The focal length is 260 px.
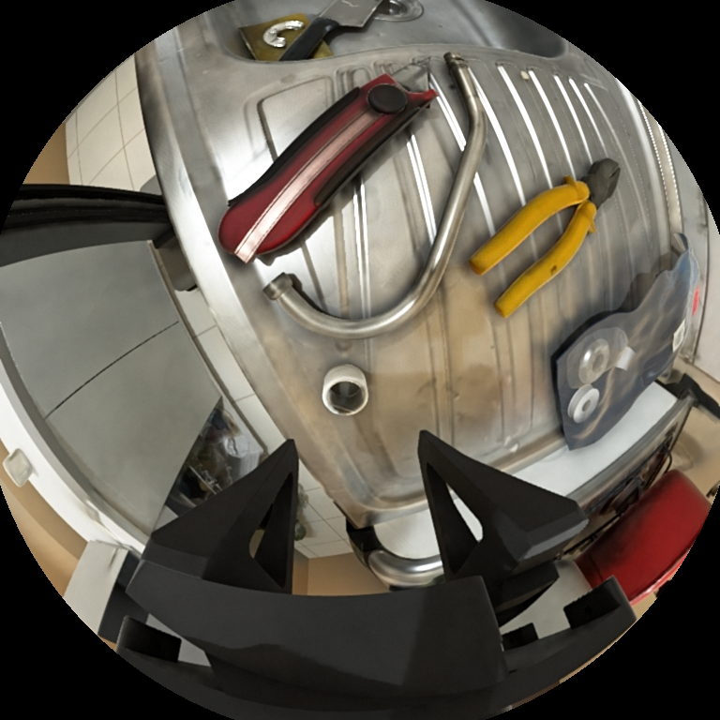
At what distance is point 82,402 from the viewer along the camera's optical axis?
0.39 m

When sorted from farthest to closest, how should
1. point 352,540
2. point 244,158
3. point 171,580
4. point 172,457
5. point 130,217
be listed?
1. point 172,457
2. point 130,217
3. point 352,540
4. point 244,158
5. point 171,580

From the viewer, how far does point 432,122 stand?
11.6cm

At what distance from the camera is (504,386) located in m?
0.20

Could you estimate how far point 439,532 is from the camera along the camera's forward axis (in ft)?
0.28

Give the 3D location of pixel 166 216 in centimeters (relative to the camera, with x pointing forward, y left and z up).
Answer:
(51.2, 53.8, 40.0)

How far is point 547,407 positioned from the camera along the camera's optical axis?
0.711ft

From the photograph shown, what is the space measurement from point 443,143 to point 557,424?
28.9 cm

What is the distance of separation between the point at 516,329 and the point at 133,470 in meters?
0.86

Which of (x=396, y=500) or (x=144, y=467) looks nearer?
(x=396, y=500)

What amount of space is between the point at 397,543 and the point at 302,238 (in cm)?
30.0

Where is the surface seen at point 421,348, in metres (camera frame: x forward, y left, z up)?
(0.180, -0.043, 0.008)

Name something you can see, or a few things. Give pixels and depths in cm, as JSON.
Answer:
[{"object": "yellow handled pliers", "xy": [594, 182], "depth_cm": 11.6}, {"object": "small white ring", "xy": [356, 404], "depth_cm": 17.7}, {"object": "stove grate", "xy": [580, 543], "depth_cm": 26.3}, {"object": "curved metal spout pipe", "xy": [435, 266], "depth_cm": 14.5}]

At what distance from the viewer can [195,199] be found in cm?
11.9

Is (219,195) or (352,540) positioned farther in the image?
(352,540)

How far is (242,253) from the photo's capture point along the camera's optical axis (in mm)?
128

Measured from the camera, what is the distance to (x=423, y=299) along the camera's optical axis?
0.15 m

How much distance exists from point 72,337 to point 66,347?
0.129 ft
